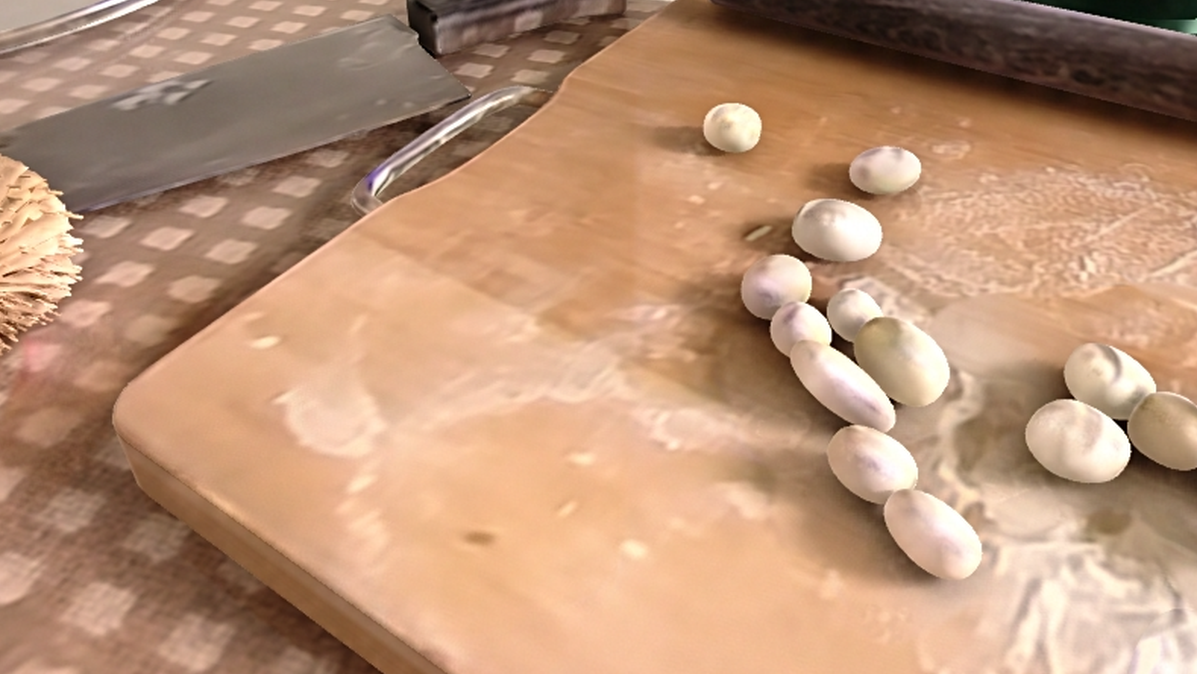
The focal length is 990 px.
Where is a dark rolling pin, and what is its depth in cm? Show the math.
Location: (1011, 31)
Endpoints: (1002, 75), (1020, 0)
Size in the image = √((1020 - 1002)² + (75 - 0)²) = 77 px
Actual size ≈ 2.5 cm
Distance from the camera = focal length × actual size / size in the image = 990 × 2.5 / 77 = 32.1 cm
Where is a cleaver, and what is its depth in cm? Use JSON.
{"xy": [304, 87], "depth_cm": 38.4}
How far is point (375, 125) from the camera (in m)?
0.356
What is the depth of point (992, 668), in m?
0.169
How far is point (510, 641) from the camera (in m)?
0.178
